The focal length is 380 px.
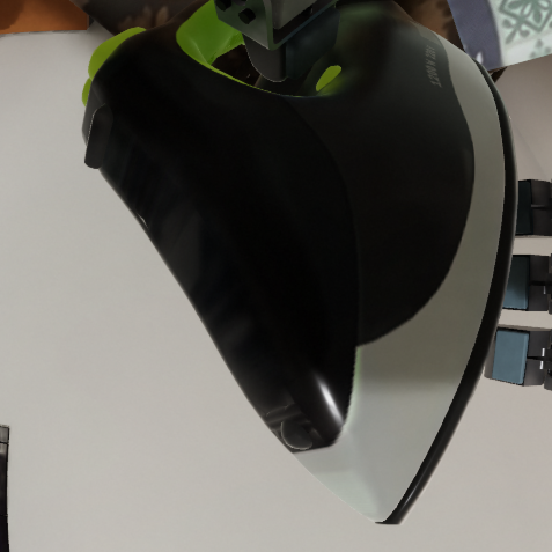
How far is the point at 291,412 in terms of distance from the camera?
7.5cm

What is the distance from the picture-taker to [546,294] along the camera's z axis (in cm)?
13.5

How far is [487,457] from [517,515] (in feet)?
0.239

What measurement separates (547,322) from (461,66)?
0.420 metres

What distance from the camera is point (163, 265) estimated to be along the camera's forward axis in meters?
0.304

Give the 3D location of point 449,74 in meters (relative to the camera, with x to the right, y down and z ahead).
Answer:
(0.055, -0.067, 0.105)

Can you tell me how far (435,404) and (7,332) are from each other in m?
0.289

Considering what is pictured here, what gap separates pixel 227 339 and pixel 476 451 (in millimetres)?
312

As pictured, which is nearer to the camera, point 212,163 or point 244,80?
point 212,163

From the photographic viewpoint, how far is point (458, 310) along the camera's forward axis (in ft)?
0.252

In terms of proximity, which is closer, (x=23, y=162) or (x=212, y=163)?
(x=212, y=163)

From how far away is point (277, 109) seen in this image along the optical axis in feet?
0.285

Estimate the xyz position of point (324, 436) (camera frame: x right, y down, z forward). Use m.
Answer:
(0.009, 0.032, 0.071)

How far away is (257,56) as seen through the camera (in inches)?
4.14

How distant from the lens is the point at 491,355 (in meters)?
0.150

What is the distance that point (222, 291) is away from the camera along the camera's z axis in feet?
0.268

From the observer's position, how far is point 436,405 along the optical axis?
7.4cm

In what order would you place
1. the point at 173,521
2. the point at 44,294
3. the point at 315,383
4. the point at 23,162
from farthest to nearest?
1. the point at 23,162
2. the point at 44,294
3. the point at 173,521
4. the point at 315,383

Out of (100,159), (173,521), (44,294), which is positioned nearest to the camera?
(100,159)

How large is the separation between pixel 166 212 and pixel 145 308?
0.212 m

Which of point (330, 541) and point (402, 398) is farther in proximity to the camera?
point (330, 541)

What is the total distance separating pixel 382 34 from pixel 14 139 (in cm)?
38.1

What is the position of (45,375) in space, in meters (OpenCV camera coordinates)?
(-0.165, 0.069, 0.235)
